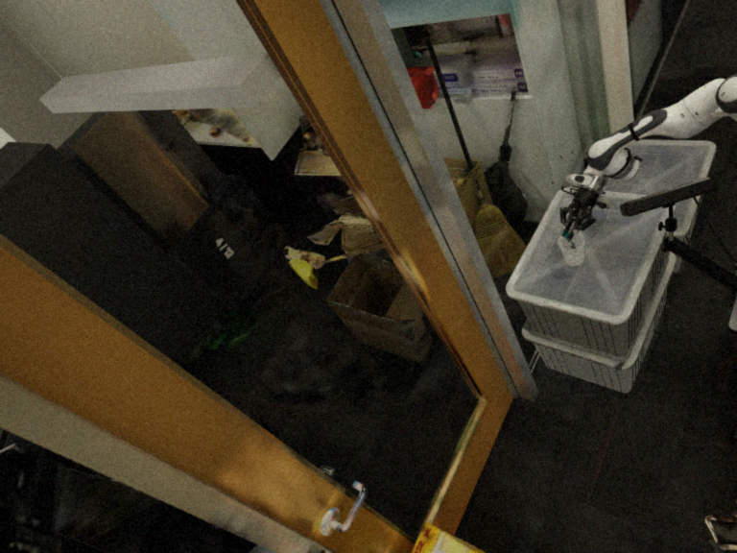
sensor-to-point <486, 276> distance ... 5.7 feet
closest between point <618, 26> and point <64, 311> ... point <64, 311>
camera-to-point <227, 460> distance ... 3.7 feet
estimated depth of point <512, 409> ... 7.8 feet
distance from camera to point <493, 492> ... 7.2 feet
